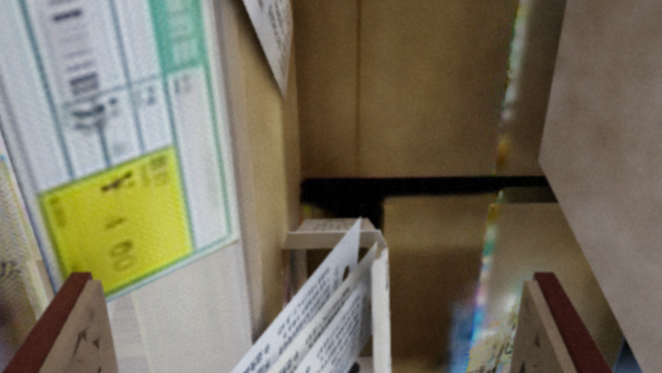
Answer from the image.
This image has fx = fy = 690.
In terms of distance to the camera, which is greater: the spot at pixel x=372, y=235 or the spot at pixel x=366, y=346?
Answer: the spot at pixel x=366, y=346
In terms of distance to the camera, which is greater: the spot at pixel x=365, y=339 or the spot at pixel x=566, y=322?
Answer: the spot at pixel x=365, y=339
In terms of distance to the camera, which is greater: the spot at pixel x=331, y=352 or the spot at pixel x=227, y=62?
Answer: the spot at pixel x=331, y=352
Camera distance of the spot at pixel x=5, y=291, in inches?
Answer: 10.7 inches
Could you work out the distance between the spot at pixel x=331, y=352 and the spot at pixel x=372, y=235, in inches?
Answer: 2.3 inches
